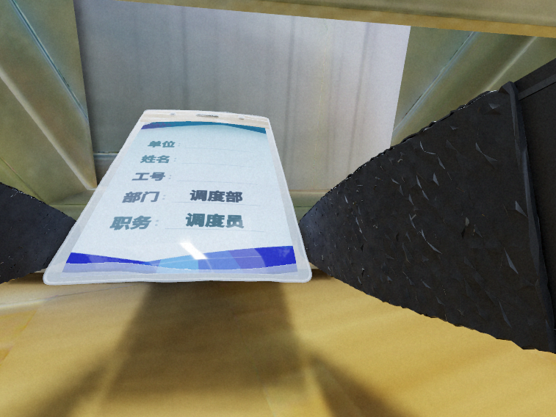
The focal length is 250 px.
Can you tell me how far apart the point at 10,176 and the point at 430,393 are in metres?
0.280

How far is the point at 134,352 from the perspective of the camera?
0.092 m

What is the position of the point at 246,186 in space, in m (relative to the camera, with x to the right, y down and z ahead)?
(-0.014, -0.008, 0.101)

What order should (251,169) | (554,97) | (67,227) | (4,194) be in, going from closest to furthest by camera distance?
(554,97)
(4,194)
(67,227)
(251,169)

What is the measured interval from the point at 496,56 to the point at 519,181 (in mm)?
275

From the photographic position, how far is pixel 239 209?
9.0cm

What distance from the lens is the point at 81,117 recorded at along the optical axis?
260 mm

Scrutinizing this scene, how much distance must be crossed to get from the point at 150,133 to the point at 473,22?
172 mm

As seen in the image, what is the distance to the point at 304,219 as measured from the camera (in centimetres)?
8.6

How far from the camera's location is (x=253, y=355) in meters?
0.098

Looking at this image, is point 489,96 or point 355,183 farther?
point 355,183

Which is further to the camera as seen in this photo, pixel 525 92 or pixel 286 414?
pixel 286 414

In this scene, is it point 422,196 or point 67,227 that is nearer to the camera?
point 422,196

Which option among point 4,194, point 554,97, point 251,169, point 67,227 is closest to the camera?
point 554,97

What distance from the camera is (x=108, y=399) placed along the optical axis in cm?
7.4

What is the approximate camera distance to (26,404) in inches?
2.70

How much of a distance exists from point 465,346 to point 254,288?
9.9cm

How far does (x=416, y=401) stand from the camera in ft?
0.291

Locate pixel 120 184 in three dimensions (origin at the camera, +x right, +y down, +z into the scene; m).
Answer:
(-0.061, -0.009, 0.090)

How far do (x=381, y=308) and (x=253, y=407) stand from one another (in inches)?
3.39

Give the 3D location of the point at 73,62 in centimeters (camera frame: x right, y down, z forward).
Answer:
(-21.7, -15.2, 24.8)

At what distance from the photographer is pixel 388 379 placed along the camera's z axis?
0.314ft

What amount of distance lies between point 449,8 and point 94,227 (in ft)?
0.607
